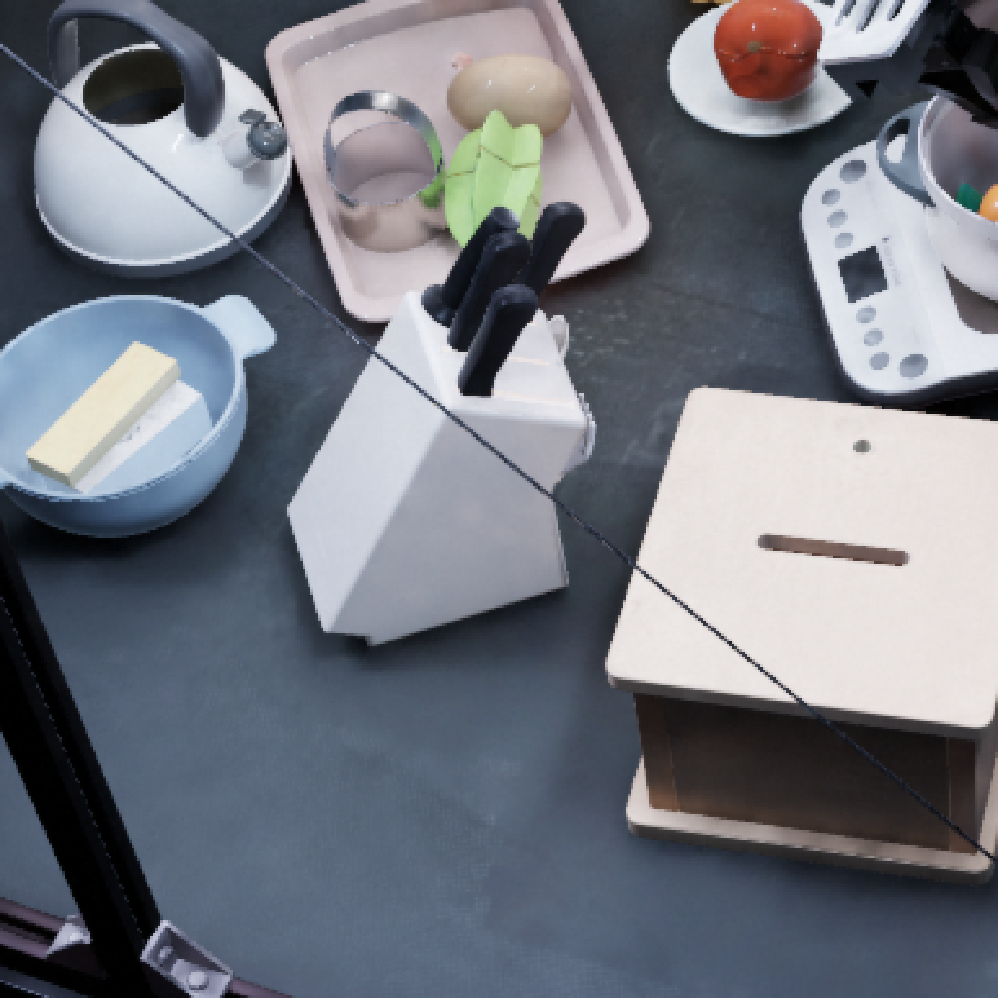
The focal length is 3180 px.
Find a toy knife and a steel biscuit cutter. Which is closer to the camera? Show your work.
Toy knife: pixel (520, 298), depth ≈ 123.5 cm
Steel biscuit cutter: pixel (378, 146), depth ≈ 152.1 cm
Compare the depths: 123.5 < 152.1
Closer: toy knife
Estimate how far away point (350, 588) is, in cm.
131.9
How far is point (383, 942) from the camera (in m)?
1.263
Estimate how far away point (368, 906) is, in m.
1.274
